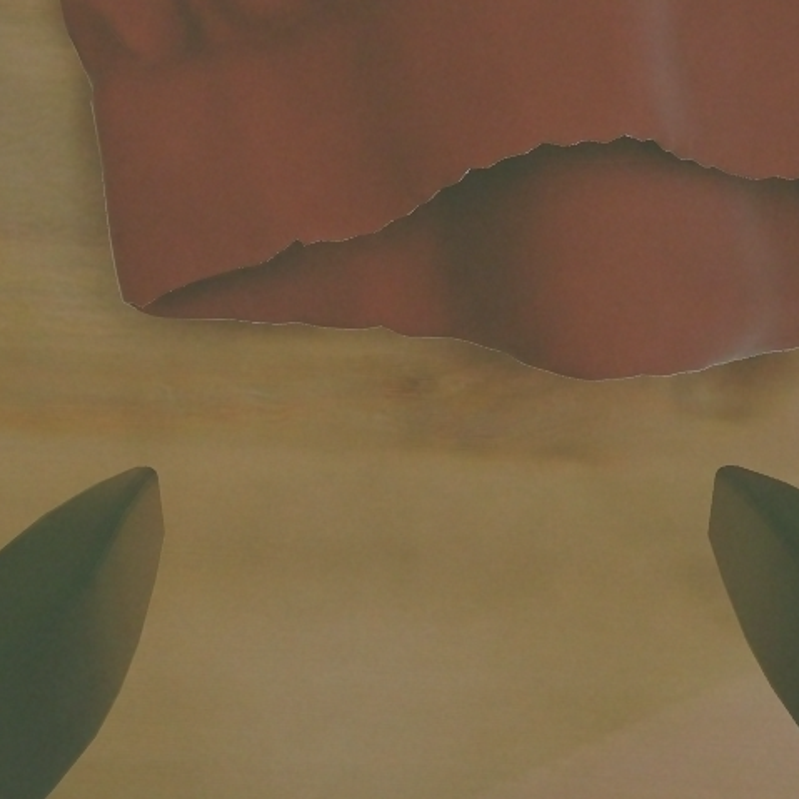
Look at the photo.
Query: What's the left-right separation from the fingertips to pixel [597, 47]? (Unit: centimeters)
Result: right by 3.0 cm
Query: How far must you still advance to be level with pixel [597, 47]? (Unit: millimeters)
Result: 57 mm
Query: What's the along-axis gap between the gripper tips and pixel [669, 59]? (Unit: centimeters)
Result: 6.6 cm
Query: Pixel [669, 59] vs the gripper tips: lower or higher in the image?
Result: higher
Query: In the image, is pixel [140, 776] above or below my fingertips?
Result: below
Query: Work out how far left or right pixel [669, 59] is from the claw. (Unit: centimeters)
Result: right by 4.5 cm
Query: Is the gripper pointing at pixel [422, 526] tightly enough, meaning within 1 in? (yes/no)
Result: no
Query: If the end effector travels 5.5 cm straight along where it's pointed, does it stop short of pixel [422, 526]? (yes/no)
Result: yes
